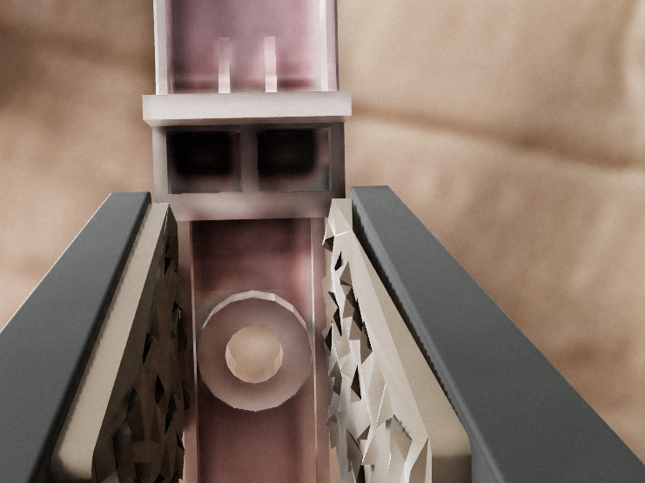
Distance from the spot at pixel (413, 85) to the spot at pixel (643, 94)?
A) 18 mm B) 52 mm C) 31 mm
C
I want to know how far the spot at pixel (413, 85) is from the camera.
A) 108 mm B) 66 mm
A
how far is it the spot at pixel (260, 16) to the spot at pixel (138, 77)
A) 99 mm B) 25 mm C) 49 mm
B
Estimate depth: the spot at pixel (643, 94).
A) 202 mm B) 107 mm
B
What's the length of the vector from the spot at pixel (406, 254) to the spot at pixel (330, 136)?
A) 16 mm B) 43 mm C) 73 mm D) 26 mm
D
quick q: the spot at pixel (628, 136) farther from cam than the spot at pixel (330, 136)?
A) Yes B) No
A
